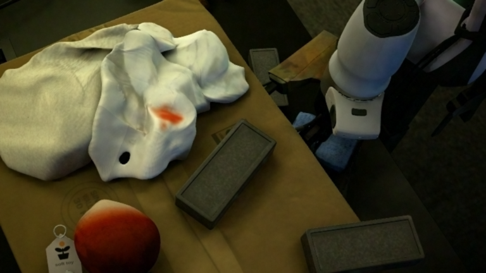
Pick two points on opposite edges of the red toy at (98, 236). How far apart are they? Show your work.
Real size ≈ 10.4 cm
Edge pixels: (56, 236), (160, 236)
Apparent size = 160 - 56 = 104 px
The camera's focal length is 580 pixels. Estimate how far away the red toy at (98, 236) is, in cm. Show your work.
Distance = focal length · real size / apparent size = 580 · 10.4 / 104 = 58.0 cm
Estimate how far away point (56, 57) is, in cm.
68.2
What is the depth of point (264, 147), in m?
0.67
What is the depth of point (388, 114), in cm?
127.3
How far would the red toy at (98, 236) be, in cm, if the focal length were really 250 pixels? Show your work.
Distance = focal length · real size / apparent size = 250 · 10.4 / 104 = 25.0 cm
